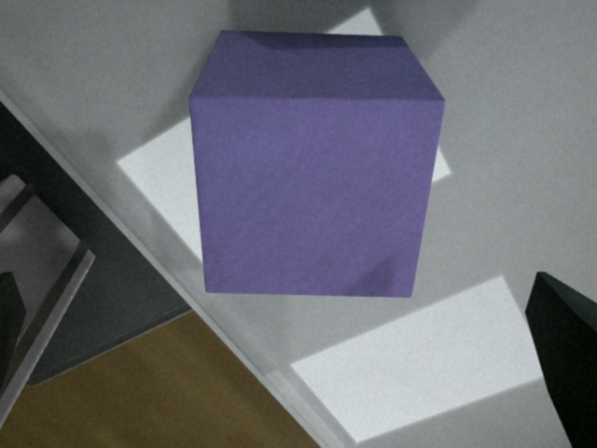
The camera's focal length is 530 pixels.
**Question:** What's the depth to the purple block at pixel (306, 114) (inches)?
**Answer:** It's 4.9 inches away.

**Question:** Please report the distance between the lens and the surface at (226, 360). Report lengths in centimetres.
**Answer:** 130.4 centimetres, roughly.

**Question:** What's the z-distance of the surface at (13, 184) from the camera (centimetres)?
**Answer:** 73.2 centimetres.

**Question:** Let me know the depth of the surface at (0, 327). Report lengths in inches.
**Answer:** About 3.7 inches.

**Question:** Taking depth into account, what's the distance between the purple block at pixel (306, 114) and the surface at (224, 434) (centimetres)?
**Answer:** That's roughly 147.4 centimetres.

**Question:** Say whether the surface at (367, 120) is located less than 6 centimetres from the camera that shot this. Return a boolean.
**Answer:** false

